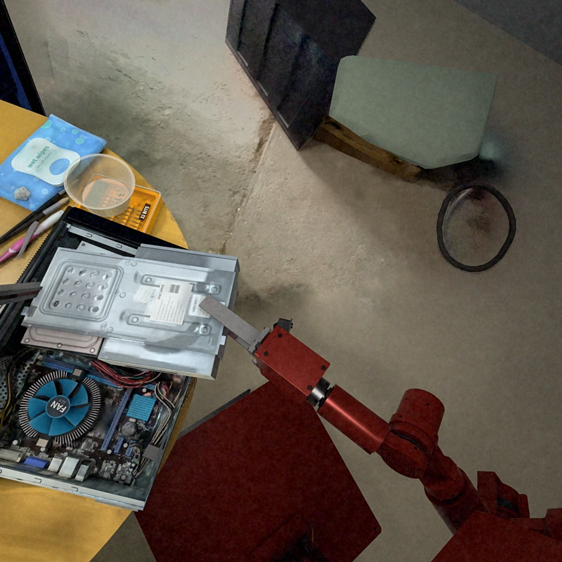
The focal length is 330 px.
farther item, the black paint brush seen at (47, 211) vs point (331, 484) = point (331, 484)
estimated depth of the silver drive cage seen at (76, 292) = 448 mm
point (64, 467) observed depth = 477 mm
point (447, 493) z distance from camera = 410 mm
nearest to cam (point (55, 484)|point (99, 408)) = point (55, 484)
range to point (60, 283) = 453 mm
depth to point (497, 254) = 1892 mm
